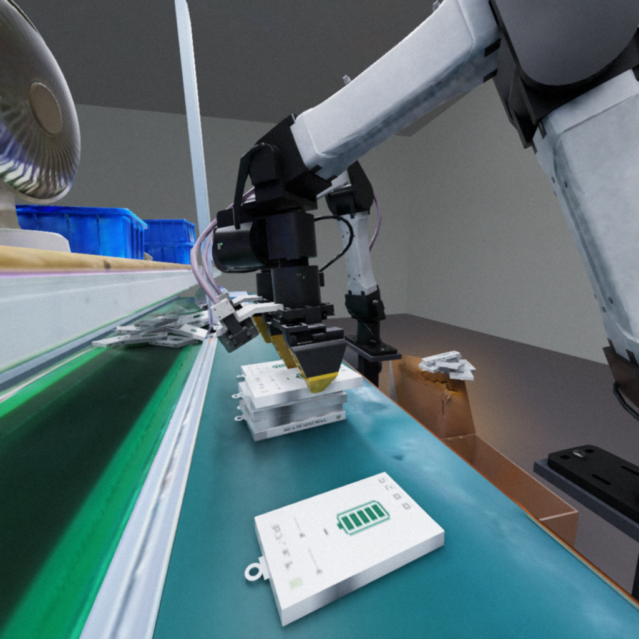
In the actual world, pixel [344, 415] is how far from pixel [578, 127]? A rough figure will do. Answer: 0.38 m
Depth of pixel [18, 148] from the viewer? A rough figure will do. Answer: 0.24 m
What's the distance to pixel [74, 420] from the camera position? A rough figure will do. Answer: 0.49 m
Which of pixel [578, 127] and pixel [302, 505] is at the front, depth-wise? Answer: Pixel [578, 127]
